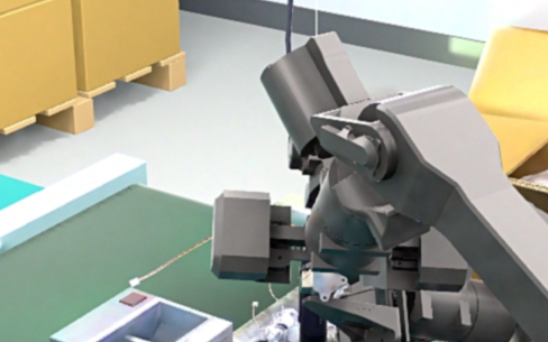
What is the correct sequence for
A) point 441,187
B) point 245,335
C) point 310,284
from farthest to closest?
point 245,335
point 310,284
point 441,187

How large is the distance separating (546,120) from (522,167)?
8.9cm

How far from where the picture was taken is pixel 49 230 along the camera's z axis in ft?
6.080

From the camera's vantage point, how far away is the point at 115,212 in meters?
1.907

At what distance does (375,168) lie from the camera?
0.780m

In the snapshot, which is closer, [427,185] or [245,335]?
[427,185]

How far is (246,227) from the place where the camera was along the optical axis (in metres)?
0.929

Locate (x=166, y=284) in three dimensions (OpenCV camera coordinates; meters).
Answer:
(-0.139, 0.147, 1.707)

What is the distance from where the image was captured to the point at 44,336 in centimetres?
158.6

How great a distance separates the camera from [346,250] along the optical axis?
884 mm

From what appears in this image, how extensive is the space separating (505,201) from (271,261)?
0.227m

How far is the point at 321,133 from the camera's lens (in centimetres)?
81.0

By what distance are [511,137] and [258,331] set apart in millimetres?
469

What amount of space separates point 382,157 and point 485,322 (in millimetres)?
369

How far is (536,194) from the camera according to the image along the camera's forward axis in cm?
139.0

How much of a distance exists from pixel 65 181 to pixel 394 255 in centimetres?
106.9

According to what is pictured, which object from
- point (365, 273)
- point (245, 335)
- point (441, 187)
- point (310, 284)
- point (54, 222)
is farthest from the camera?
point (54, 222)

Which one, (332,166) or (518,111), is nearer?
(332,166)

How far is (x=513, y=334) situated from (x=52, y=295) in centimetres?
74.0

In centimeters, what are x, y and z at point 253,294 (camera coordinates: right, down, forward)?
(-2.7, 15.8, 168.2)

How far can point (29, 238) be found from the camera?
1830 millimetres

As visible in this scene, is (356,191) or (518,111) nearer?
(356,191)

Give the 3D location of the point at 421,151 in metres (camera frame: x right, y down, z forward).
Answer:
(0.085, -0.011, 0.761)
